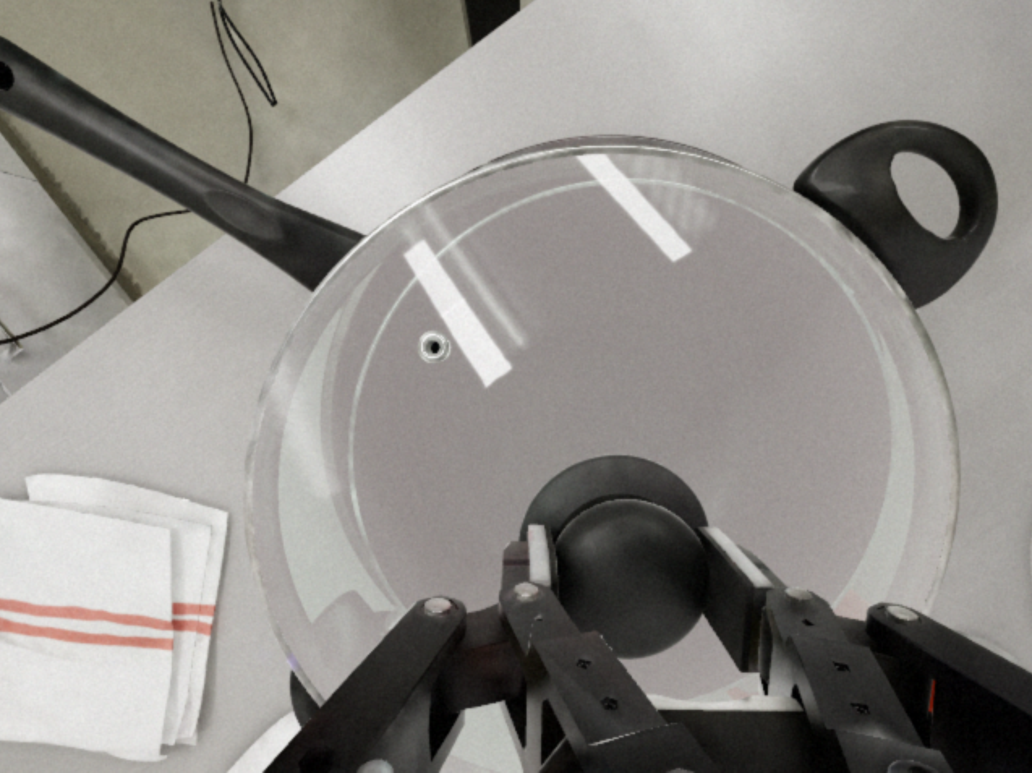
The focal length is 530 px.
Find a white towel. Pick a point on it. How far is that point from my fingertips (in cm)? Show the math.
Where the fingertips would meet: pixel (618, 553), depth ~ 16.1 cm
White towel: pixel (83, 610), depth ~ 34.7 cm
Forward = object depth - fingertip depth = 34.7 - 16.1 = 18.6 cm
Right of the fingertips ~ -31.5 cm
Down from the fingertips ~ 9.6 cm
Distance = sqrt(forward**2 + right**2 + down**2) = sqrt(18.6**2 + (-31.5)**2 + 9.6**2) = 37.8 cm
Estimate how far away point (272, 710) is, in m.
0.374
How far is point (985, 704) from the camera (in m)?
0.088
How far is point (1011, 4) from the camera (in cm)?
31.7
